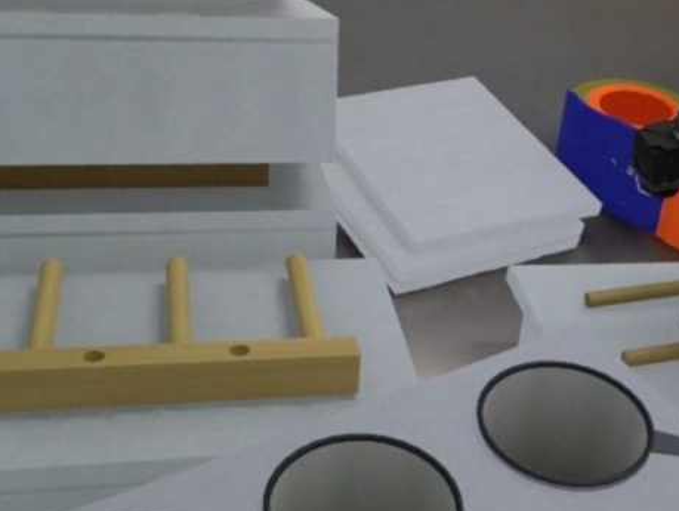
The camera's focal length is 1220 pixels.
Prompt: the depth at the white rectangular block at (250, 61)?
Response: approximately 543 mm

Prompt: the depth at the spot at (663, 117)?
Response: approximately 933 mm

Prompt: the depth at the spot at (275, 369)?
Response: approximately 476 mm

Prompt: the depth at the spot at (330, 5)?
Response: approximately 1184 mm

